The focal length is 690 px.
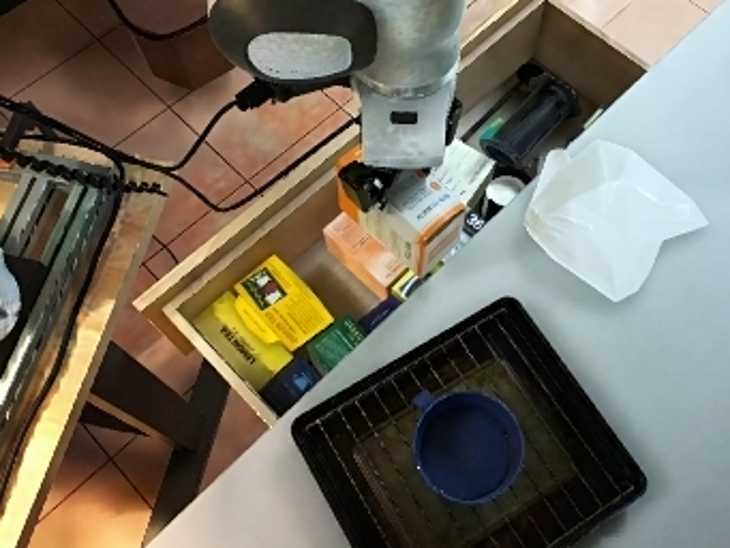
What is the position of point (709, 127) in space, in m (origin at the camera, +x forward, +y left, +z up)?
(0.879, -0.455, 0.193)

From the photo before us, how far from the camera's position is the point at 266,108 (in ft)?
6.829

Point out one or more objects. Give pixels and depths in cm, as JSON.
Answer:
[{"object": "blue cup", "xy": [474, 448], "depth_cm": 70.4}, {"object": "yellow tea box", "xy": [264, 358], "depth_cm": 92.9}, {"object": "black cylinder", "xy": [549, 93], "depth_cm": 108.6}]

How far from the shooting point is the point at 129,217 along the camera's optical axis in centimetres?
106.3

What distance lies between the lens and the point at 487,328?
2.581ft

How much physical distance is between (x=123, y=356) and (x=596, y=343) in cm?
74.2

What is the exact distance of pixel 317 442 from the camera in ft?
2.455

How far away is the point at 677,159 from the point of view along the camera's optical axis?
2.830 feet

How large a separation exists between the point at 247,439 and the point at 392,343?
1011mm

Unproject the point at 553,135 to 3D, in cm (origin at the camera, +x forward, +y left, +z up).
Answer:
(112.9, -31.4, 23.0)

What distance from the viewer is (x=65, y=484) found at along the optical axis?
1.681 metres

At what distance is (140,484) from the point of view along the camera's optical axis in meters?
1.669

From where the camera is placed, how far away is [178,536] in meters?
0.722

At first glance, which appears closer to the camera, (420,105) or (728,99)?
(420,105)

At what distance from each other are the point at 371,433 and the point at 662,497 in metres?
0.315

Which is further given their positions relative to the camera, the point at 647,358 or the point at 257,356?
the point at 257,356

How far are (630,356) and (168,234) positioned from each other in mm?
1450

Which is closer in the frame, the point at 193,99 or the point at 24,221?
the point at 24,221
